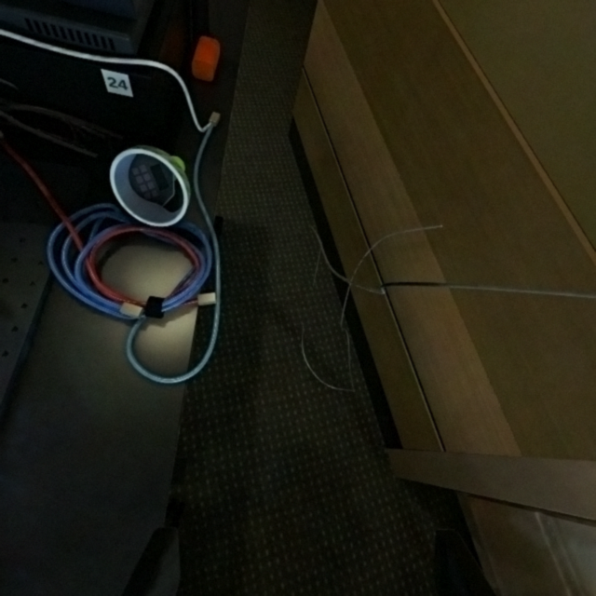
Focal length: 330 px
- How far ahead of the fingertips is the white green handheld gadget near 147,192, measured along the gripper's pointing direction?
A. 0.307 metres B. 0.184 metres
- A. 0.307 metres
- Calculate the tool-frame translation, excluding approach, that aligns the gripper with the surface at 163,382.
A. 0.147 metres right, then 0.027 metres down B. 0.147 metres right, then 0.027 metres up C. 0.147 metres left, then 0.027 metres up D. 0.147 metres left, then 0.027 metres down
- D. 0.147 metres left, then 0.027 metres down
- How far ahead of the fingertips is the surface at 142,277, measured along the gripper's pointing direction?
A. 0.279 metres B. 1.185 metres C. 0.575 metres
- A. 0.279 metres
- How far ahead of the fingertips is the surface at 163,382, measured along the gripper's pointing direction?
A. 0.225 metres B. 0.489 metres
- A. 0.225 metres
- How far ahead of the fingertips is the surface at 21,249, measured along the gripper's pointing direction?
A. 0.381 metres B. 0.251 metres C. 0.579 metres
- B. 0.251 metres
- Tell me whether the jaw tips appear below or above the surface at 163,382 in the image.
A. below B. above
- A. below
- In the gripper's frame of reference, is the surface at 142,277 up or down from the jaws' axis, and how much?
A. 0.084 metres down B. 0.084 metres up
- B. 0.084 metres up
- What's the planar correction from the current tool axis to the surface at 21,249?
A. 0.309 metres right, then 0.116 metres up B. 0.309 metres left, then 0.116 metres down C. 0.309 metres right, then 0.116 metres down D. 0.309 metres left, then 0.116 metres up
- D. 0.309 metres left, then 0.116 metres up
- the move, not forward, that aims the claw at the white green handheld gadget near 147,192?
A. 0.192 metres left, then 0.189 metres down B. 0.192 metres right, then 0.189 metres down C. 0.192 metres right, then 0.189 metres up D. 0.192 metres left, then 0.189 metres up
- D. 0.192 metres left, then 0.189 metres up
